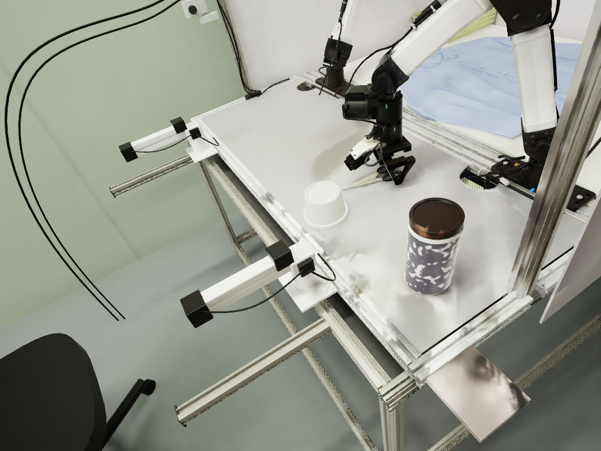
Question: Between the spot at pixel (567,3) and the upturned tub seen at (323,215), which is nearer the lens?
Answer: upturned tub seen at (323,215)

Question: Tell me how far it is between the upturned tub seen at (323,215) and the spot at pixel (301,437). In m, please. Digits only.
Answer: 0.85

Question: farther from camera: the spot at pixel (301,437) than the spot at pixel (214,239)? Return a boolean.
Answer: false

Question: Need to know how much deeper the spot at pixel (55,313) is than the spot at pixel (394,66). In m, please. Digits only.
Answer: 1.14

